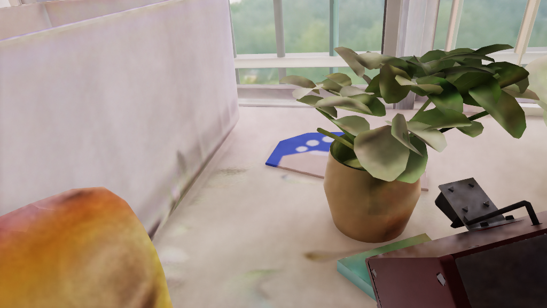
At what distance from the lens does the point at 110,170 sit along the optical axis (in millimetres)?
288

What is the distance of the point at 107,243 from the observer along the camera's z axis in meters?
0.192

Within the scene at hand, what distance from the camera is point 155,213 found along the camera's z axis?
1.185 ft

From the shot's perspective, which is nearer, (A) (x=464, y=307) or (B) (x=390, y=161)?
(A) (x=464, y=307)

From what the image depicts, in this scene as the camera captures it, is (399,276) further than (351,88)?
No

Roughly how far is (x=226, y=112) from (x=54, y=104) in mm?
324

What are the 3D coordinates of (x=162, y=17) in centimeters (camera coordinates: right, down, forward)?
(-11.1, -13.7, 34.8)

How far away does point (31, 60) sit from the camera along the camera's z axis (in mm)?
211

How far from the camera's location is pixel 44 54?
0.720ft

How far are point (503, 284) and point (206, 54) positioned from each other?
0.409 metres

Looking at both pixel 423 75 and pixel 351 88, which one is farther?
pixel 423 75

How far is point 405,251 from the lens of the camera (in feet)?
0.650

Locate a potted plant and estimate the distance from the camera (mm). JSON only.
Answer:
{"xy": [365, 187], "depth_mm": 318}

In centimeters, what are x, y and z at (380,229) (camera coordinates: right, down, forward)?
(10.4, 7.4, 34.0)

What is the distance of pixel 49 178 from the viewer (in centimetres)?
23.0

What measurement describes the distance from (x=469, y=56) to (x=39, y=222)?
0.322 metres

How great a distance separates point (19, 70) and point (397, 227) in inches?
12.97

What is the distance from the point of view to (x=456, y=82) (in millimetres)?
289
